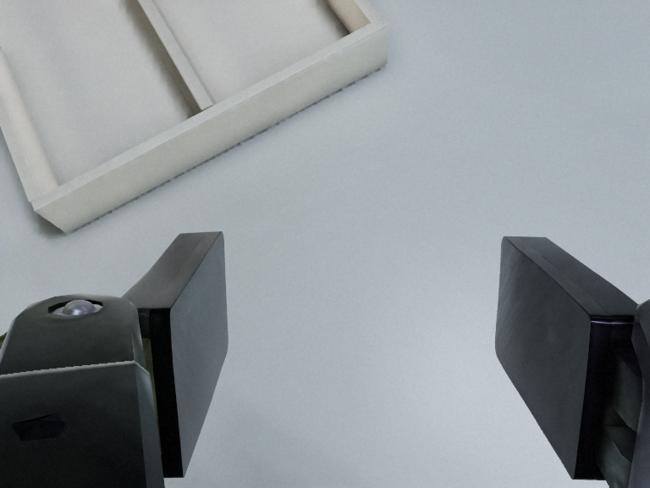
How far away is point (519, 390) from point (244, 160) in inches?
9.08

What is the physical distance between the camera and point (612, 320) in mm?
70

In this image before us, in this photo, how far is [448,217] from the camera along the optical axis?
0.924 feet

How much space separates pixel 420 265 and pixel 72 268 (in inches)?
6.30

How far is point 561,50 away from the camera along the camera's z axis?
12.24 inches

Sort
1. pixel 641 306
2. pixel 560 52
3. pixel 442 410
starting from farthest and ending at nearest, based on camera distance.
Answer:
1. pixel 560 52
2. pixel 442 410
3. pixel 641 306

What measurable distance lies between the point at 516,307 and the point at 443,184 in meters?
0.20

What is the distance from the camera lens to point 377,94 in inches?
12.35

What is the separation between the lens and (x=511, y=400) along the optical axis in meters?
0.25

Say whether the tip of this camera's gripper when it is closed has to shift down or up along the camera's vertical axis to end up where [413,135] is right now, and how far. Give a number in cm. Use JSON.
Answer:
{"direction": "up", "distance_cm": 5.9}

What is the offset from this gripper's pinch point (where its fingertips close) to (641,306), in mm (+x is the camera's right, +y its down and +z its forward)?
(26, -1, -46)

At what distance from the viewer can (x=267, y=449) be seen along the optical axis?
0.25m

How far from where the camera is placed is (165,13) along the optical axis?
35.2 centimetres

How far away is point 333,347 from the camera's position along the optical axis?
0.865 ft

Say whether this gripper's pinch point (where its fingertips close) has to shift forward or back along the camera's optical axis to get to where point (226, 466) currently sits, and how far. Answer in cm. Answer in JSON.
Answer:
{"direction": "forward", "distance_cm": 13.9}

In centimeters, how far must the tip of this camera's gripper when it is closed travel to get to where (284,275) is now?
17.1

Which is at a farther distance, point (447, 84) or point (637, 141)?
point (447, 84)

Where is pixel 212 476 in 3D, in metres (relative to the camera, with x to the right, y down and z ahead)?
(-0.044, 0.091, 0.249)

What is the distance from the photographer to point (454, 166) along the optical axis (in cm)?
29.2

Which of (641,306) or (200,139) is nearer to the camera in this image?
(641,306)

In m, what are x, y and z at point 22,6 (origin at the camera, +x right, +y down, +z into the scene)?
(-0.176, -0.138, 0.368)

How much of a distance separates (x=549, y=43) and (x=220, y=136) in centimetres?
16.8

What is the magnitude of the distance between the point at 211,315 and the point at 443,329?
7.09 inches

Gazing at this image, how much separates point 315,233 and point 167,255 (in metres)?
0.19

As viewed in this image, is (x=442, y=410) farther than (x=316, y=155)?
No

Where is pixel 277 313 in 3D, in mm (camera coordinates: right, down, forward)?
(-21, 30, 273)

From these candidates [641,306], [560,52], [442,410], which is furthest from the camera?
[560,52]
